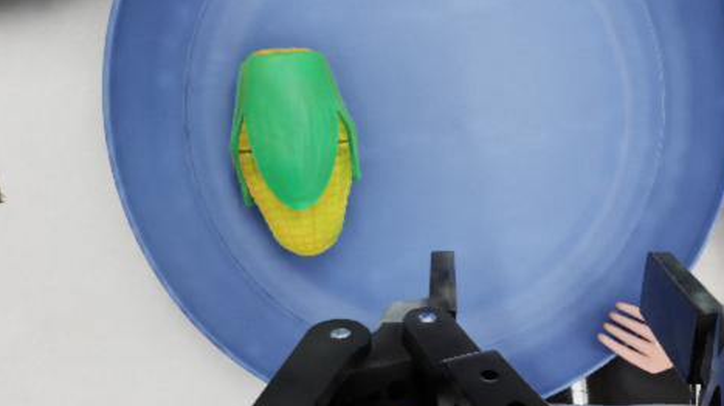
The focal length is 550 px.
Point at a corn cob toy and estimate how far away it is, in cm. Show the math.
Pixel: (295, 123)
Edges: (284, 48), (303, 255)
Size in pixels = sqrt((303 - 284)^2 + (255 - 48)^2) = 208 px
True size: about 7.5 cm
Depth = focal length * true size / size in pixels = 550 * 7.5 / 208 = 19.8 cm
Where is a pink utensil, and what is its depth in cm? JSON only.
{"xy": [656, 354], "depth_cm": 25.1}
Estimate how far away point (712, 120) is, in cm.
24.5
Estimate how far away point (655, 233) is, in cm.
26.4
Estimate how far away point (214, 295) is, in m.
0.23
